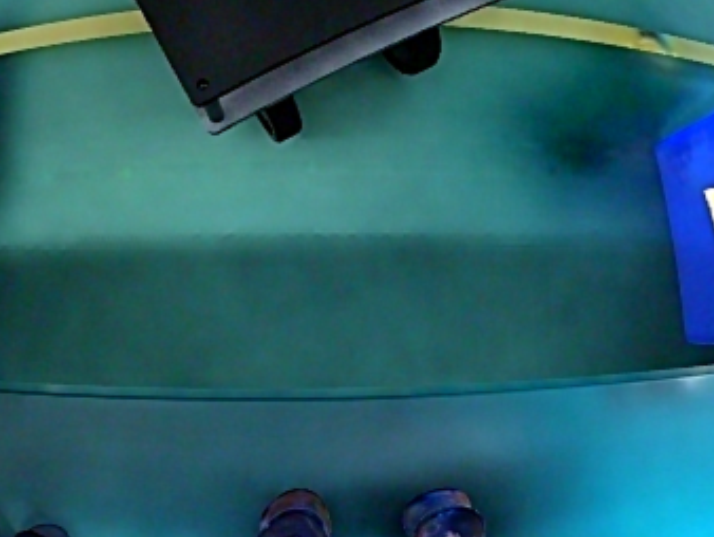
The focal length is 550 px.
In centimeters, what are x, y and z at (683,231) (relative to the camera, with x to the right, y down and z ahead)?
(63.5, -7.6, 93.1)

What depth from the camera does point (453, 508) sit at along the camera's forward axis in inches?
5.98

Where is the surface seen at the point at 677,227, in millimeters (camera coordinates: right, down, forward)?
(632, -85, 950)

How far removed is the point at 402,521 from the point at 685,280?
3.274 feet

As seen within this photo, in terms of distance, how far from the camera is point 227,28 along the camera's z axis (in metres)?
0.53

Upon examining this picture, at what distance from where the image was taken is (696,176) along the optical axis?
2.848ft

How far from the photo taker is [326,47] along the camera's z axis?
631 mm

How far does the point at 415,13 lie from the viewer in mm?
646

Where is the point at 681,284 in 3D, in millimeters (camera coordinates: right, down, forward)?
(645, 26, 955)

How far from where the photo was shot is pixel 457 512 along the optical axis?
152mm

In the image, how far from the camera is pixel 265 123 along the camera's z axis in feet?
2.85

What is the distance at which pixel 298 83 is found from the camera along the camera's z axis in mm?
624

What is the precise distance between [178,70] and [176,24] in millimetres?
59

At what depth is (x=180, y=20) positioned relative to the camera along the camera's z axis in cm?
52.8
